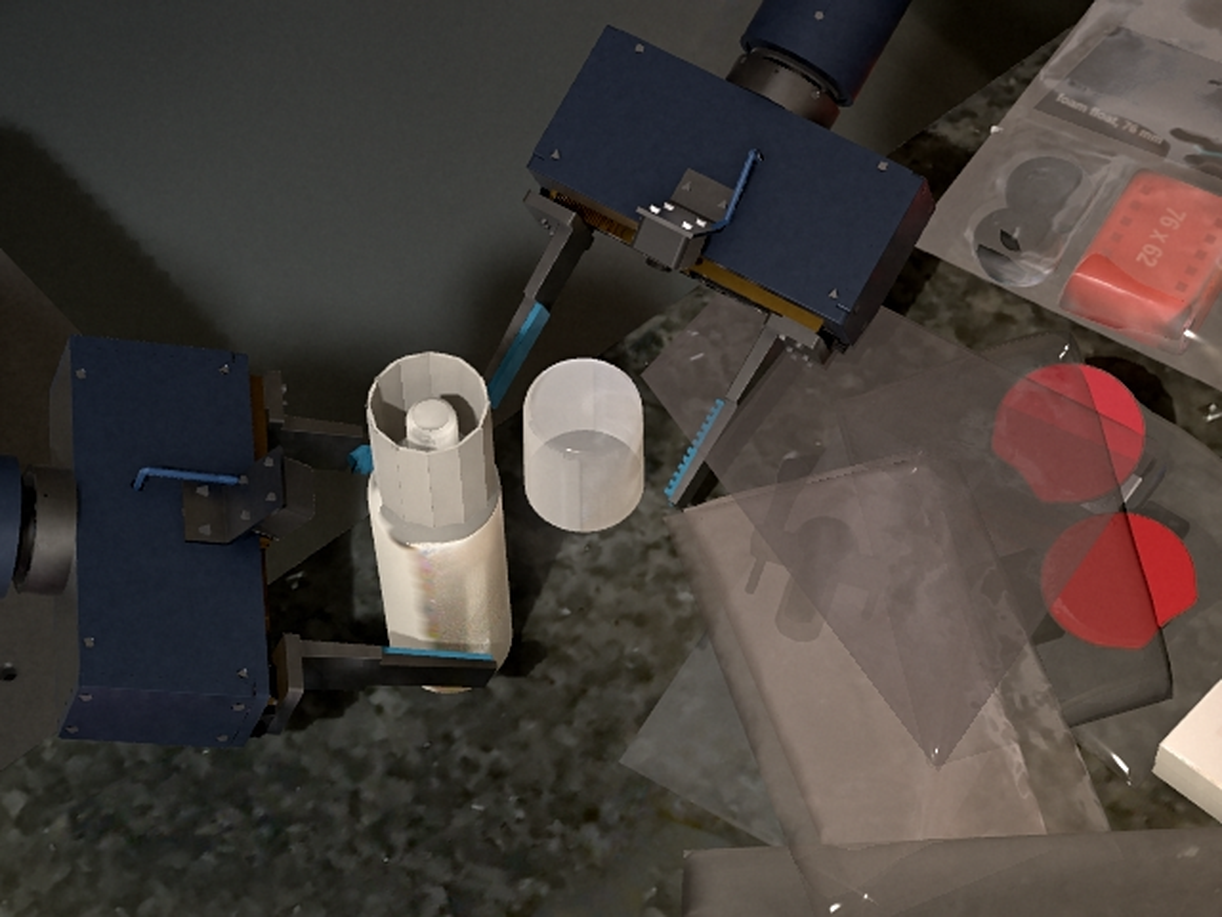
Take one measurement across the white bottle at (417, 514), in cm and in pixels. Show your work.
Physical size ~ 5.2 cm
Endpoints: (370, 518), (502, 507)
Size in pixels = sqrt((502 - 370)**2 + (518 - 507)**2) = 132 px
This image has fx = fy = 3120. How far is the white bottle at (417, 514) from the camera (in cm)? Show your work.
Depth = focal length * physical size / size in pixels = 3120 * 5.2 / 132 = 122.9 cm
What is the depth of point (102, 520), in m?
1.21
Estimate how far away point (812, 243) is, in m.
1.32
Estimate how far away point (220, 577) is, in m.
1.21
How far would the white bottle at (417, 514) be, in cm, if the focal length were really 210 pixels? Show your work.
Depth = focal length * physical size / size in pixels = 210 * 5.2 / 132 = 8.3 cm
